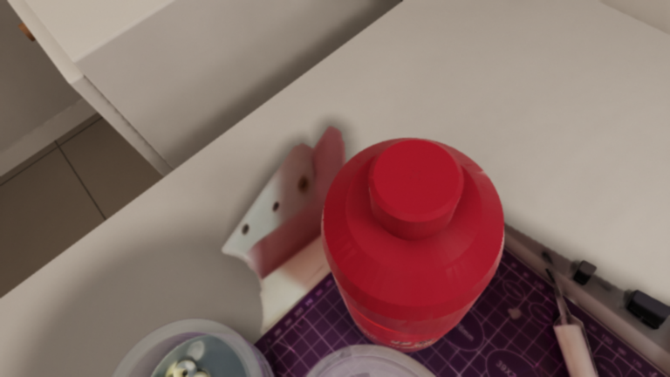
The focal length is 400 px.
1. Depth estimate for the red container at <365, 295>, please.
Depth: 16.4 cm.
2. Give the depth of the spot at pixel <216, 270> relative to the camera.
Its depth is about 31.6 cm.
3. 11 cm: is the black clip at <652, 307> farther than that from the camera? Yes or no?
Yes
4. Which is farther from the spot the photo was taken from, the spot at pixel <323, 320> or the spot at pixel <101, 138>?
The spot at pixel <101, 138>, I'd say.
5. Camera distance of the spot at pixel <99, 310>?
Around 31.3 cm.
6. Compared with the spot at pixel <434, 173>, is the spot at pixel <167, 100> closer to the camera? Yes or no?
No
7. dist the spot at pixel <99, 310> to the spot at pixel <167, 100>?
Somewhere around 25.4 cm.
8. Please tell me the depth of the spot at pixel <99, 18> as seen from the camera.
The spot at pixel <99, 18> sits about 39.6 cm away.
